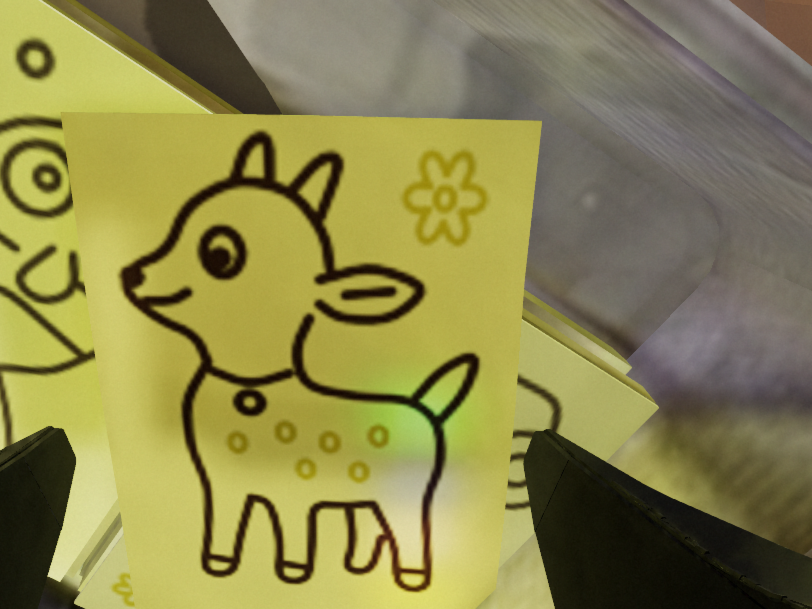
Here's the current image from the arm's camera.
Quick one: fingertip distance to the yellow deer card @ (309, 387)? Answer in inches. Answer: 0.6 inches in a straight line.
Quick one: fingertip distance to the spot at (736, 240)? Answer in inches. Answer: 3.7 inches in a straight line.
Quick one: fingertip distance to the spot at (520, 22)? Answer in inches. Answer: 3.0 inches in a straight line.
